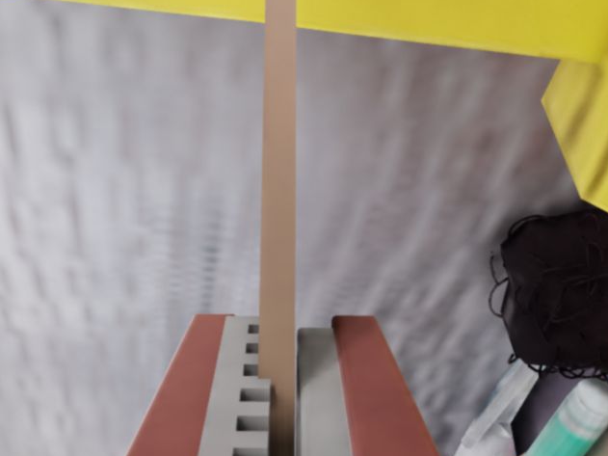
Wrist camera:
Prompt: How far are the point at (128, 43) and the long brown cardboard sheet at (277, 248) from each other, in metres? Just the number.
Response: 0.327

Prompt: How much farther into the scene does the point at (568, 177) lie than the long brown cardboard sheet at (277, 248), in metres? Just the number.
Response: 0.366

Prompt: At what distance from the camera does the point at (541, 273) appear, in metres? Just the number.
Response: 0.433

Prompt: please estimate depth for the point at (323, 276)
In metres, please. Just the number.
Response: 0.507

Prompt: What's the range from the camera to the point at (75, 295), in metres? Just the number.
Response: 0.543

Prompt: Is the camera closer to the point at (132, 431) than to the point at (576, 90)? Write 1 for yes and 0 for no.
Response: 0

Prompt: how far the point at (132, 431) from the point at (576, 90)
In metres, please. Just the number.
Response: 0.498

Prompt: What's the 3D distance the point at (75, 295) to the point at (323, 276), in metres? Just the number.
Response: 0.167

